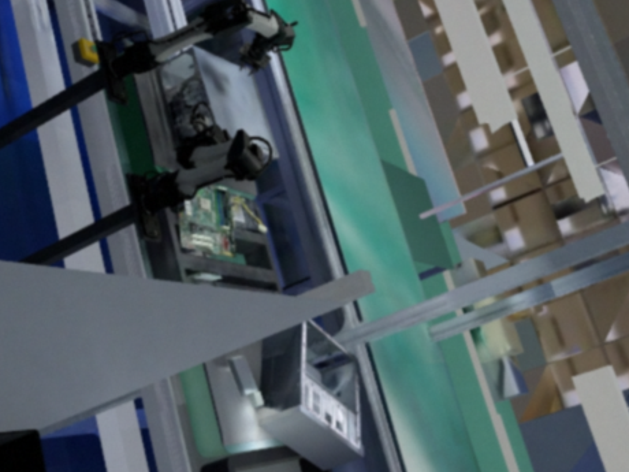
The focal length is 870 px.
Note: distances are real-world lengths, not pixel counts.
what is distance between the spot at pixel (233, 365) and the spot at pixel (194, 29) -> ~1.03 m
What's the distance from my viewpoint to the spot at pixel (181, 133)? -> ~2.95 m
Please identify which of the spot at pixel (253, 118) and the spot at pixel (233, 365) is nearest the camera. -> the spot at pixel (233, 365)
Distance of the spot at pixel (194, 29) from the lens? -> ~2.63 m
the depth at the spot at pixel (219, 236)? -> ~2.89 m
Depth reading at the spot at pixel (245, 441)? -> ~2.63 m
